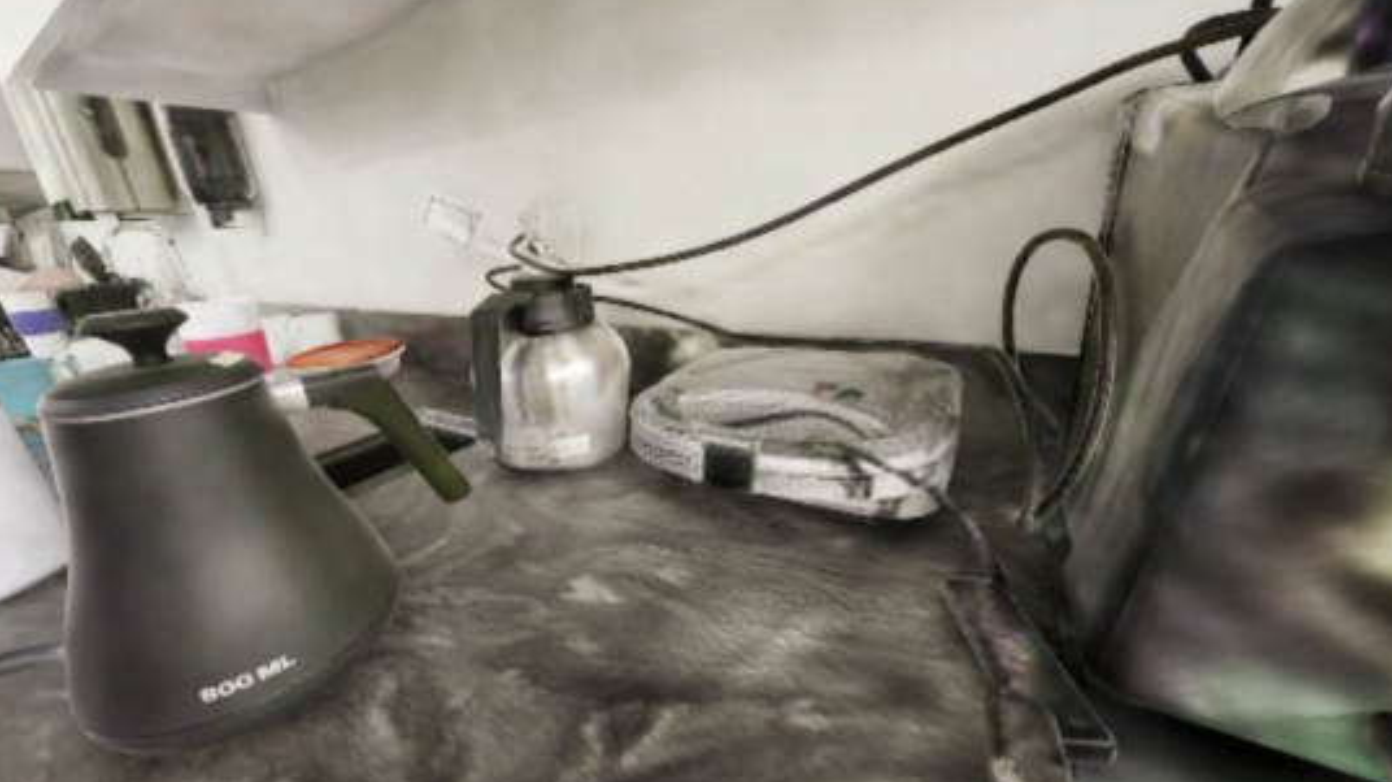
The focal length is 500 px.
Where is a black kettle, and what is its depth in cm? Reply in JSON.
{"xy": [255, 570], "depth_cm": 23.6}
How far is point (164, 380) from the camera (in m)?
0.22
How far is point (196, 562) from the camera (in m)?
0.22
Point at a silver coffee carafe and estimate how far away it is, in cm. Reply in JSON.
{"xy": [520, 341], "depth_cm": 44.5}
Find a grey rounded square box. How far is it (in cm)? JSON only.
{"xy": [814, 409], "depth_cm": 35.7}
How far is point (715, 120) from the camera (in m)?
0.51
